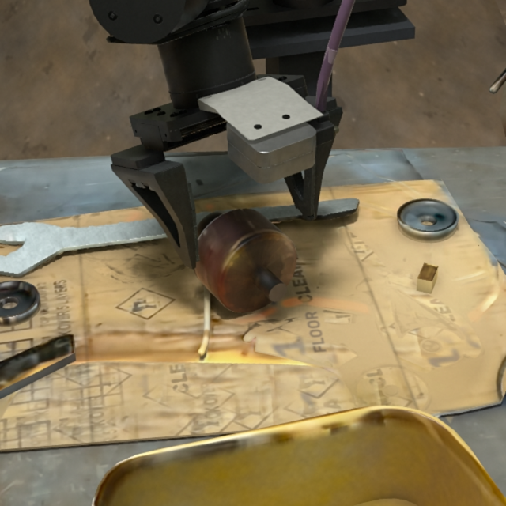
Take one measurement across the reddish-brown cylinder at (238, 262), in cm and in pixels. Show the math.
True size ≈ 6.1 cm
Endpoints: (210, 290), (275, 226)
Size in the image = √((275 − 210)² + (290 − 226)²) = 91 px
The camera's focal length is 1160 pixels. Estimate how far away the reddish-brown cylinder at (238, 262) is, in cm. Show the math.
Depth = focal length × true size / size in the image = 1160 × 6.1 / 91 = 77.8 cm
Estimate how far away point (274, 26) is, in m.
1.147
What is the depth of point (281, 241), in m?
0.773
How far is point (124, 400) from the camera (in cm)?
72.6
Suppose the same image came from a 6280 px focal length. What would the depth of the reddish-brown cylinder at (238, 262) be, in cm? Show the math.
Depth = focal length × true size / size in the image = 6280 × 6.1 / 91 = 421.0 cm
